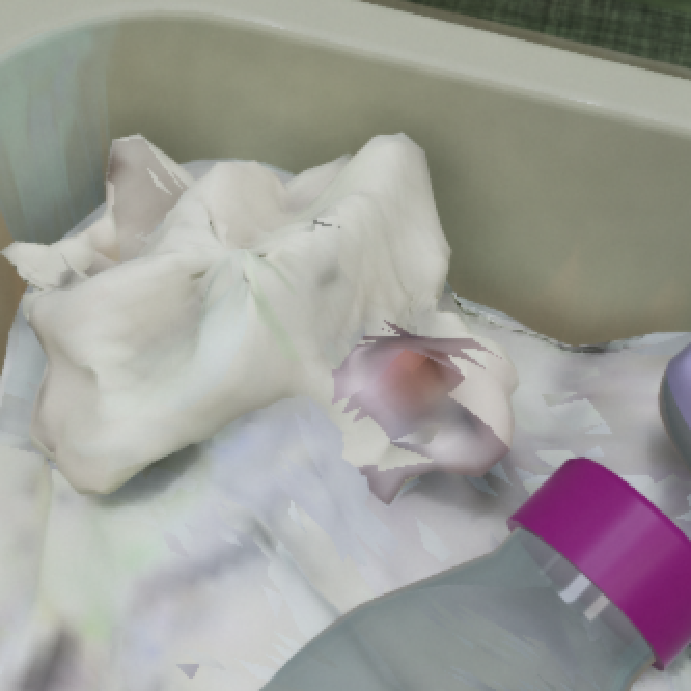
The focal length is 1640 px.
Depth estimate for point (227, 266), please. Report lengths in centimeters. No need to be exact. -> Close to 27 cm.
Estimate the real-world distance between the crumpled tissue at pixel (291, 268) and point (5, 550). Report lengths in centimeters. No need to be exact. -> About 7 cm.
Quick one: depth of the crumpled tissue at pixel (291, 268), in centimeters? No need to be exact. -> It's 27 cm away.
